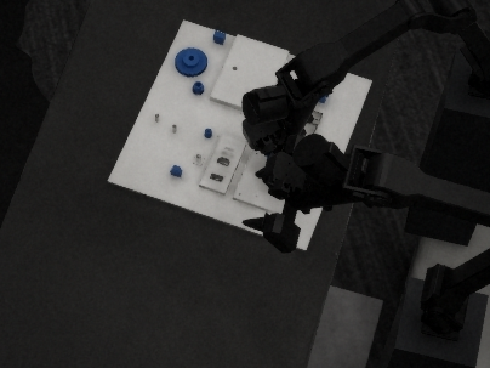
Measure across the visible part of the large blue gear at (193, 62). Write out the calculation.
True size ≈ 6.2 cm
Edges: (174, 62), (207, 62)
Size in pixels = 207 − 174 = 33 px
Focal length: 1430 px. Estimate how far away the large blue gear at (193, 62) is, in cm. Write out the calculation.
Distance from the camera = focal length × true size / size in pixels = 1430 × 6.2 / 33 = 268.7 cm
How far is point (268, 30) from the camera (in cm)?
276.9
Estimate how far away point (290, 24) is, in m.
2.774
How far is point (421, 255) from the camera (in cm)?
311.5
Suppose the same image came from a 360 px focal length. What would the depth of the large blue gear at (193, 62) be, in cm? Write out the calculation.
Distance from the camera = focal length × true size / size in pixels = 360 × 6.2 / 33 = 67.6 cm
